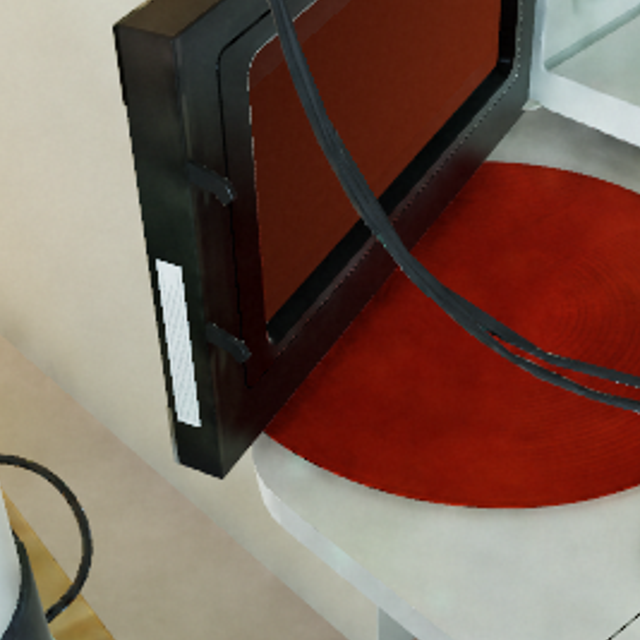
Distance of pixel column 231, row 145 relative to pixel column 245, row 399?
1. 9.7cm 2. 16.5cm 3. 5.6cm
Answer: 2.
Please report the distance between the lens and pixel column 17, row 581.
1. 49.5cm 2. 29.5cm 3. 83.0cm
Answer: 1.
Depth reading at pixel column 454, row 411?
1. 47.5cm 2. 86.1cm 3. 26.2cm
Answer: 2.
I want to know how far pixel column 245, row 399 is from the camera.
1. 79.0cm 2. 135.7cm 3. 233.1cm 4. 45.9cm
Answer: 1.
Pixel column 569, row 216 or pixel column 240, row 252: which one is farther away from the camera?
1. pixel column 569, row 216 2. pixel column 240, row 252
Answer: 1.
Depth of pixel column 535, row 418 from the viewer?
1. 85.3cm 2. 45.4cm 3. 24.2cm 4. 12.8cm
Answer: 1.
